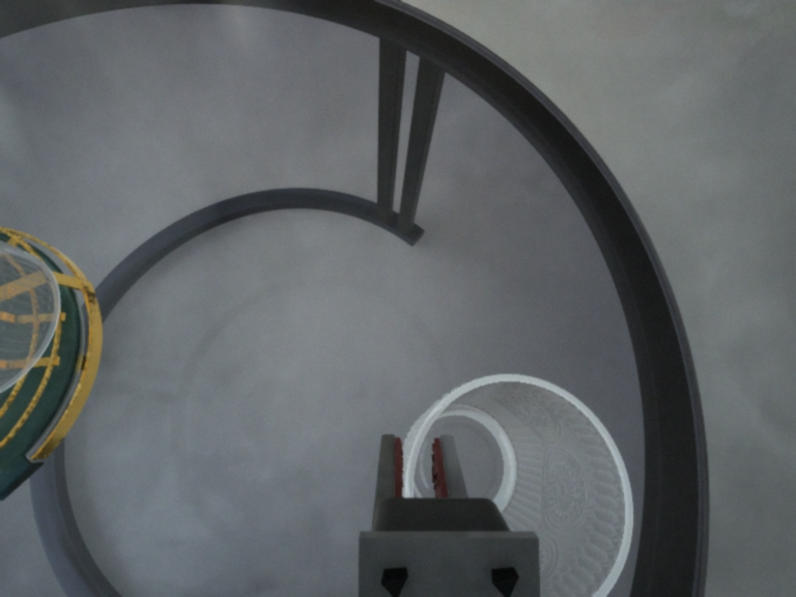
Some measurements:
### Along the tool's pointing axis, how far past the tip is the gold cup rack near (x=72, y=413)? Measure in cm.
7.7

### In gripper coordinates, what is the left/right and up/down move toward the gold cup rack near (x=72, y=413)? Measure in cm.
21.1 to the left and 3.7 down

